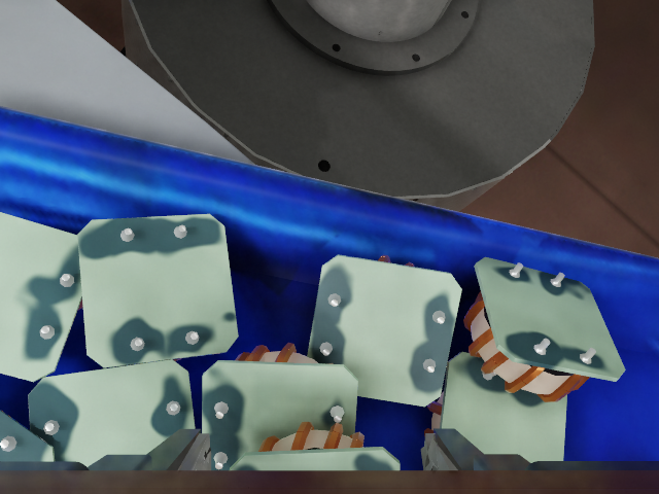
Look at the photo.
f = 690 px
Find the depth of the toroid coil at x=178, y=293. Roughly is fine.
Looks like 17 centimeters.
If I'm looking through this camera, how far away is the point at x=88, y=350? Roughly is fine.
Looks like 16 centimeters.
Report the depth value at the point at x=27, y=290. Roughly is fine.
Estimated at 16 centimeters.
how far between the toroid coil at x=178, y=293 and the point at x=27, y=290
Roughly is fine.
3 centimeters
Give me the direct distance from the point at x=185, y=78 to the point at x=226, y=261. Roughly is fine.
About 52 centimeters.
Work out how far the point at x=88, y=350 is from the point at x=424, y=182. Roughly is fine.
Somewhere around 56 centimeters.
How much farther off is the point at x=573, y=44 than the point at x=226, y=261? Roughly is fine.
Around 62 centimeters, I think.
